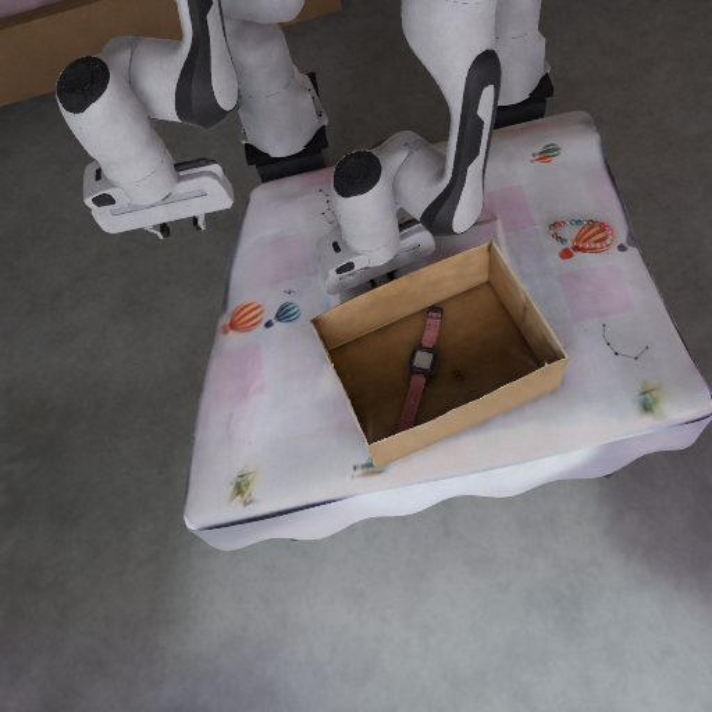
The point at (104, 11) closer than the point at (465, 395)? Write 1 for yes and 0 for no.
0
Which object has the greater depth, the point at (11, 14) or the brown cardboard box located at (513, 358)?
point at (11, 14)
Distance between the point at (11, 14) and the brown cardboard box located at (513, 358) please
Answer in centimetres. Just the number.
204.6
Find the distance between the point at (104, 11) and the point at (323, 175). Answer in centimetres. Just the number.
132.6
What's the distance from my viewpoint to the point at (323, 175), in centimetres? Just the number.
124.3
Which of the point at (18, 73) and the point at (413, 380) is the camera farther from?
point at (18, 73)
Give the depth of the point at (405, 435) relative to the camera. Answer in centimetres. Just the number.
89.4
